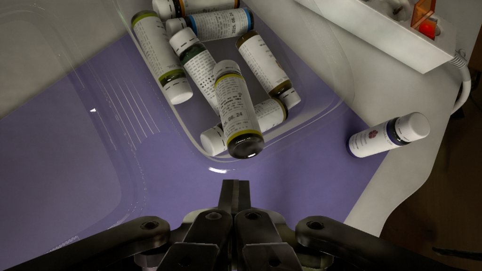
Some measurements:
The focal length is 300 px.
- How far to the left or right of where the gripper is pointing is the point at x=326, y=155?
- right 3 inches
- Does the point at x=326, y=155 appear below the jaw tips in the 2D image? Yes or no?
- no
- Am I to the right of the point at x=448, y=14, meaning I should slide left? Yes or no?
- no
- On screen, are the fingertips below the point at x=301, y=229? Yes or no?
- no
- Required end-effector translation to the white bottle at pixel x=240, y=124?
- right 0 inches, up 1 inch, forward 2 inches
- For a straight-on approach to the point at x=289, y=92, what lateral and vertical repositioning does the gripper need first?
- right 2 inches, up 2 inches
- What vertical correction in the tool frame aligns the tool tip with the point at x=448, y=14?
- up 6 inches
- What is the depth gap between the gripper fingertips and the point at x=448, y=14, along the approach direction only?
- 12 inches
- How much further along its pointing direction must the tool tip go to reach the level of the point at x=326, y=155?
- 6 inches
